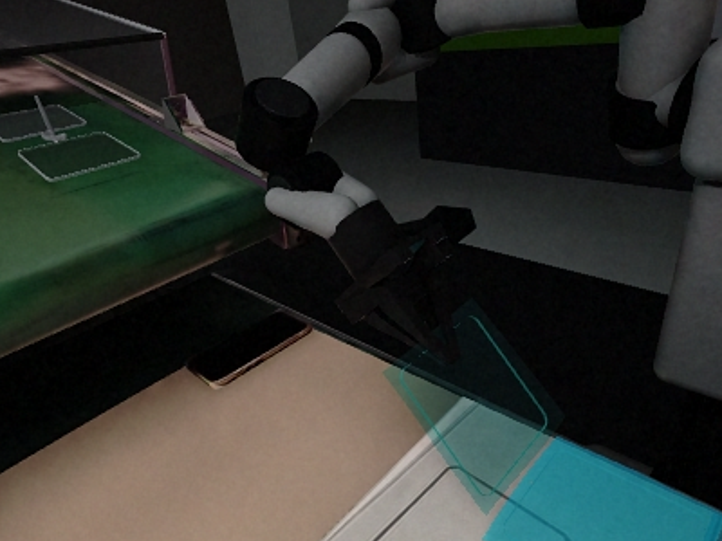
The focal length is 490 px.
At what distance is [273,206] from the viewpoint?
422 millimetres

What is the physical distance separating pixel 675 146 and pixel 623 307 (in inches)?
59.74

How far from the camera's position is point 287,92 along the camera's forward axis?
1.400ft

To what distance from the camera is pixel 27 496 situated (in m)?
0.470

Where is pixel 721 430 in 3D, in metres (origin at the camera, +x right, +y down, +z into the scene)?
(0.543, 0.241, 0.711)

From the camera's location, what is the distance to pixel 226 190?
1.845ft

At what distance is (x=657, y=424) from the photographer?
1.361 m

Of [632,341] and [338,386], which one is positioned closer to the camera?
[338,386]

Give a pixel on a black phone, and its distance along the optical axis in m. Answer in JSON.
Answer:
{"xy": [219, 357], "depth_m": 0.622}

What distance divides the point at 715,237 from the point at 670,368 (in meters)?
0.185

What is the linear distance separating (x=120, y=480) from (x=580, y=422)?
1307mm

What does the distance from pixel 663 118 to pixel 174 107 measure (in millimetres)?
593

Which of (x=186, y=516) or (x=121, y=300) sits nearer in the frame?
(x=186, y=516)

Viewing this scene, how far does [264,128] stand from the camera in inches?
16.19

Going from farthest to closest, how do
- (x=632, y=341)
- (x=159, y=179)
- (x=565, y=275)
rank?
(x=565, y=275)
(x=632, y=341)
(x=159, y=179)

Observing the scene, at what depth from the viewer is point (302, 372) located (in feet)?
1.931

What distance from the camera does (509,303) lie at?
2.021m

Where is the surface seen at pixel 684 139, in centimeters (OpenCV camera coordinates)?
(32.4, -12.9, 49.2)
